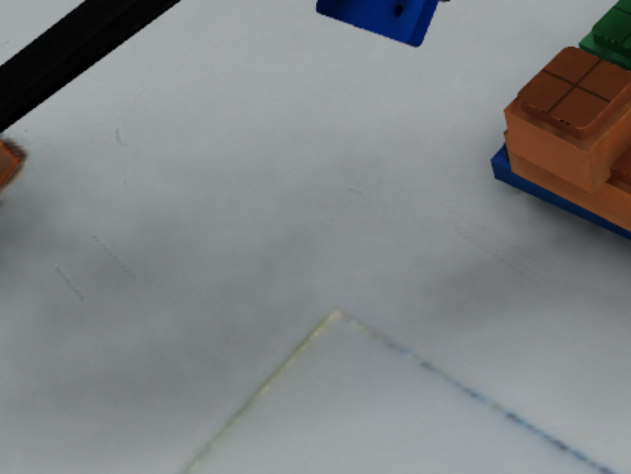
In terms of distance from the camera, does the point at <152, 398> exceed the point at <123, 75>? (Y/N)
N
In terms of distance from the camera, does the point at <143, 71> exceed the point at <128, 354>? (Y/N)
Y
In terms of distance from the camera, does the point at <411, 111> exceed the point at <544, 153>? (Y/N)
Y
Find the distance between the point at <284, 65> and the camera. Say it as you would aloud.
Four hundred eighty-eight millimetres
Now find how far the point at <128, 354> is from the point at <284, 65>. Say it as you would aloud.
One hundred thirty-two millimetres
